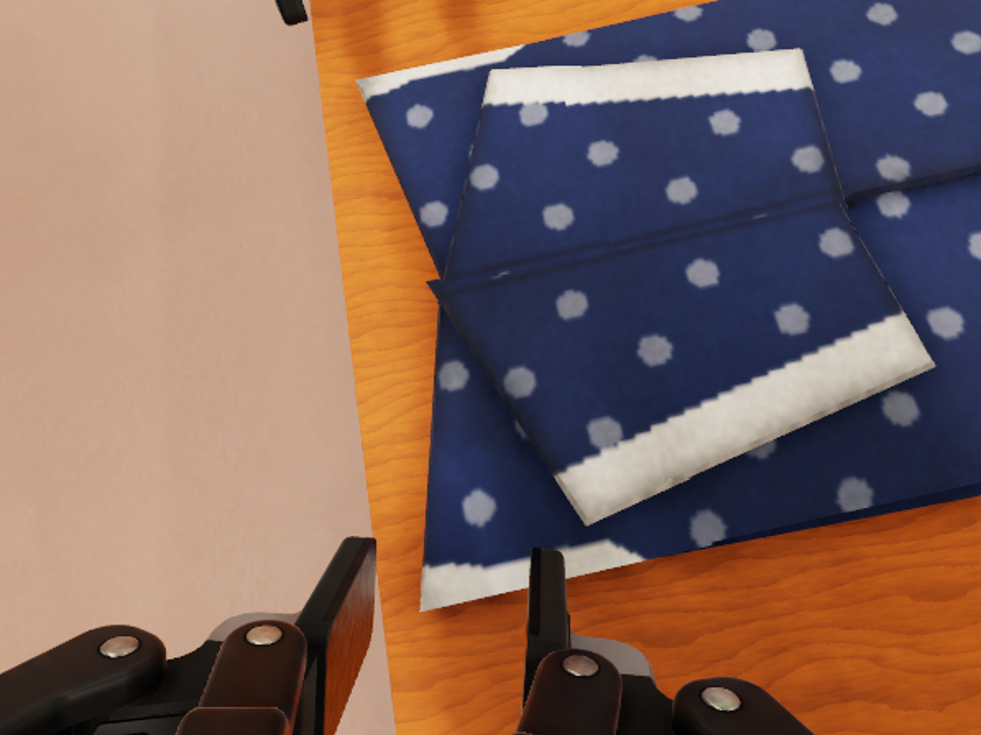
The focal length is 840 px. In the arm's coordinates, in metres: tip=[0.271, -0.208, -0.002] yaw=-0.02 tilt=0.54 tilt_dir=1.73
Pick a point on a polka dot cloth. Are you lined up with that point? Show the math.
Polka dot cloth: at (763, 239)
Going straight down, the gripper lands at: (486, 607)
Gap right in the image: about 0.069 m
Gap up in the image: about 0.098 m
Image right, in the arm's axes = (cos(yaw), sin(yaw)) = (cos(-0.02), sin(-0.02)) = (1.000, -0.020)
Image up, in the arm's axes = (-sin(yaw), cos(yaw)) = (0.020, 1.000)
Move = gap right * image right + gap up * image up = 0.069 * (1.000, -0.020) + 0.098 * (0.020, 1.000) = (0.071, 0.097) m
New position = tip + move = (0.271, -0.208) + (0.071, 0.097) = (0.342, -0.111) m
Length of the move = sqrt(0.071^2 + 0.097^2) = 0.120 m
Lined up (within 0.02 m)? 0.120 >= 0.02, so no
